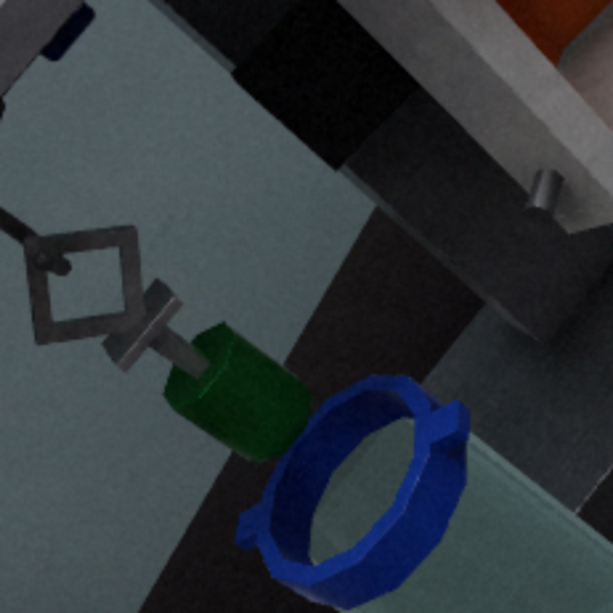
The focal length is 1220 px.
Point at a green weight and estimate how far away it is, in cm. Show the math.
Position in the image: (221, 362)
Endpoints: (23, 250), (310, 410)
Span in the image = √((310 - 23)² + (410 - 250)²) = 329 px
Actual span ≈ 6.0 cm
Depth = focal length · actual span / span in the image = 1220 · 6.0 / 329 = 22.2 cm
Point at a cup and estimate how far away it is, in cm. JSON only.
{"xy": [330, 534], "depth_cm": 27.4}
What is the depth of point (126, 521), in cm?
72.8
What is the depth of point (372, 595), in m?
0.241
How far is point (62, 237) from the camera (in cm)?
20.9
